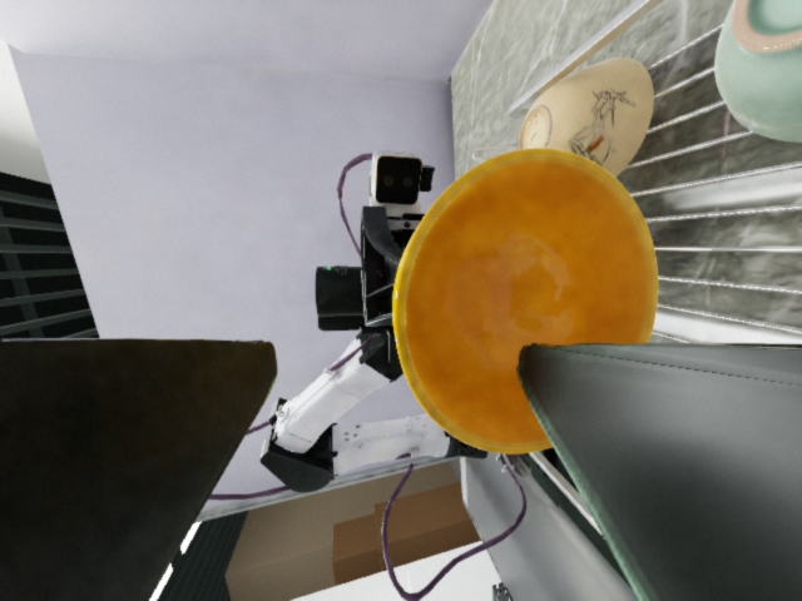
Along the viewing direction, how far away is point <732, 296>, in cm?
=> It's about 21.4 centimeters away.
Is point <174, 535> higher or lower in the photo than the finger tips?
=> In the photo, point <174, 535> appears lower than the finger tips.
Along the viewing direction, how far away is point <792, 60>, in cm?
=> It's about 11.6 centimeters away.
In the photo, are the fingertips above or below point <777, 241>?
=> The fingertips appear below point <777, 241> in the photo.
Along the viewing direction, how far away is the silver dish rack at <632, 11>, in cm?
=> It's about 17.2 centimeters away.
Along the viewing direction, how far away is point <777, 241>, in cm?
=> It's about 18.8 centimeters away.
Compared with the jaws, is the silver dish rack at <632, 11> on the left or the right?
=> Right, judging by the image.
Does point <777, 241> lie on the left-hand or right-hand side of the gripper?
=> right
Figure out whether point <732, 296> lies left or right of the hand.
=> Right, I think.
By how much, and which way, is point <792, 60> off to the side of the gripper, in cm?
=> Looks like 16.9 centimeters right.
